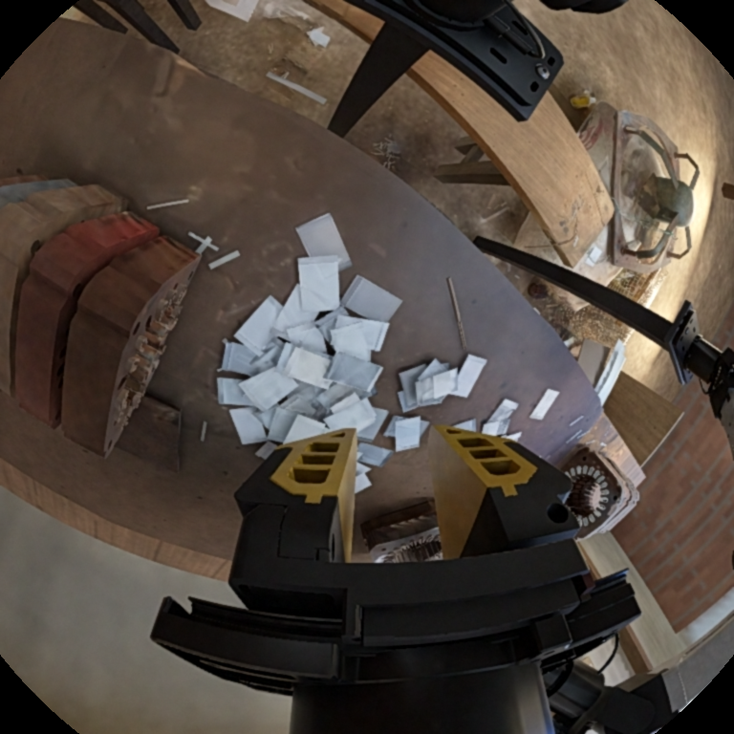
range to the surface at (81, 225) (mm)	105
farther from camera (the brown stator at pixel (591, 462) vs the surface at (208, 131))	brown stator at pixel (591, 462)
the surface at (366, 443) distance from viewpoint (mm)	316
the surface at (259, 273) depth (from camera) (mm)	212
